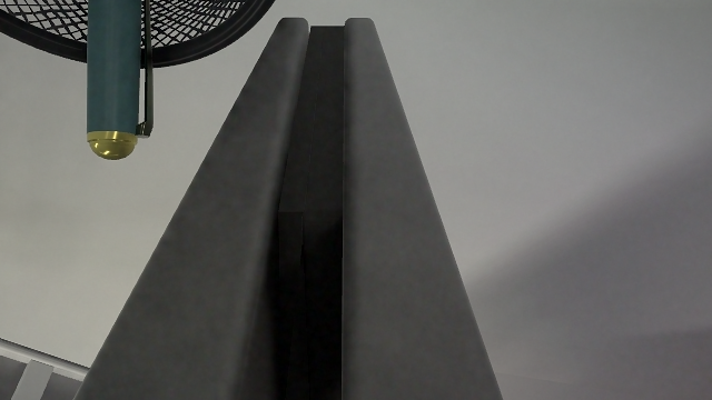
* **required fingertip move to reach the teal cylinder located at <120, 123>:** 4.8 centimetres left; 1.9 centimetres down; 4.0 centimetres forward
* **required fingertip move to reach the spot at <138, 0>:** 4.6 centimetres left; 0.3 centimetres up; 6.0 centimetres forward
* **TCP lateral offset to the black mesh pen cup located at <183, 51>:** 3.6 centimetres left
